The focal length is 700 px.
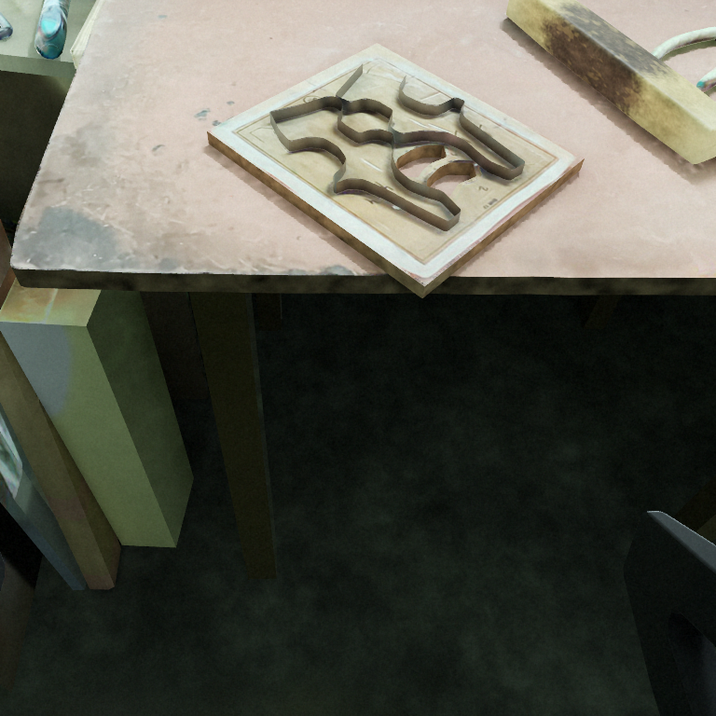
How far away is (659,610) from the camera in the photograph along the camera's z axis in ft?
0.338

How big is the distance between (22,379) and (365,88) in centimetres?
67.8

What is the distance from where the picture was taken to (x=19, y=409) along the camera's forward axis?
1.053 metres

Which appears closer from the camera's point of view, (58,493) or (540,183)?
(540,183)

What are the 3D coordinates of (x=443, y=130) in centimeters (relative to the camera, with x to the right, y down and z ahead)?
(7.5, -19.8, 61.1)

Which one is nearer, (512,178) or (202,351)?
(512,178)

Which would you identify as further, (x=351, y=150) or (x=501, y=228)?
(x=351, y=150)

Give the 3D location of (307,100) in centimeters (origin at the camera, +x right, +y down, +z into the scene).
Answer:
(-4.6, -23.1, 62.7)

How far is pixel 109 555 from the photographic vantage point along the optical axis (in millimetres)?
1429

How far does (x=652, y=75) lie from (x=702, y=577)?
0.649 metres

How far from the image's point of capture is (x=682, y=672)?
0.097 metres

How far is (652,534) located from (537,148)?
55.1cm

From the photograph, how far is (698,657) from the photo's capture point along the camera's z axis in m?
0.099

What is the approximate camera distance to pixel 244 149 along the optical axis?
0.581m

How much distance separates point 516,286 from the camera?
539mm

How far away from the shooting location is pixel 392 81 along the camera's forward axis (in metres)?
0.652

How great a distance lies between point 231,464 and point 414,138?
0.644m
